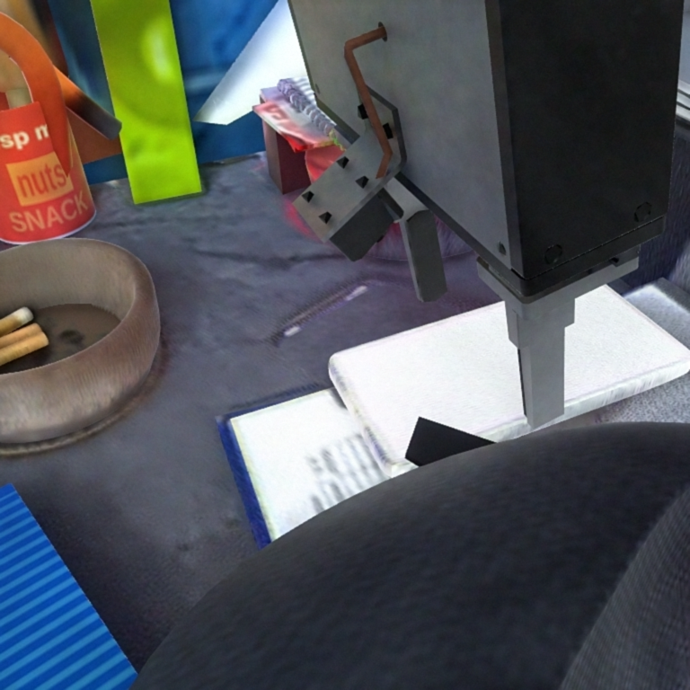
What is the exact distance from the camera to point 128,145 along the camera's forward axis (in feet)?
1.59

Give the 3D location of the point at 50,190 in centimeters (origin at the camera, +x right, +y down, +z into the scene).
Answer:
(-17.8, -9.3, 45.0)

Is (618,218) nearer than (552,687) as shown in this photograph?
No

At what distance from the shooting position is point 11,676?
21.0 cm

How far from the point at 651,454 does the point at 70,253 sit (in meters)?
0.30

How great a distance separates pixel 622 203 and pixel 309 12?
0.13 meters

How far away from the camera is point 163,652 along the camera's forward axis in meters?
0.17

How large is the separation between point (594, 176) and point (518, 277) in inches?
1.18

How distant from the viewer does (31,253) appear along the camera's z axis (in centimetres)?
37.2

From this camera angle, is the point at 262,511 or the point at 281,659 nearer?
the point at 281,659

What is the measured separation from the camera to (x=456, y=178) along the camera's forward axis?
198mm

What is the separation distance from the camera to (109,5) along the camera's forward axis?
0.45 metres

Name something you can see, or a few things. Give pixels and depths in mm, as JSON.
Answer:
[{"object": "green box", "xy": [154, 71], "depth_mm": 470}, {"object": "orange curved band", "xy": [42, 78], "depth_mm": 416}]

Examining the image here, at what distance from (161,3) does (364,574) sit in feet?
1.34

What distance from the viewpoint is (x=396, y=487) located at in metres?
0.20

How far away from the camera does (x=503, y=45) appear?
14.6 centimetres

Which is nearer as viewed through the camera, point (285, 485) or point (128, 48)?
point (285, 485)

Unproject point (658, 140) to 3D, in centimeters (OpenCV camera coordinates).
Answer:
(7.4, -4.9, 17.6)
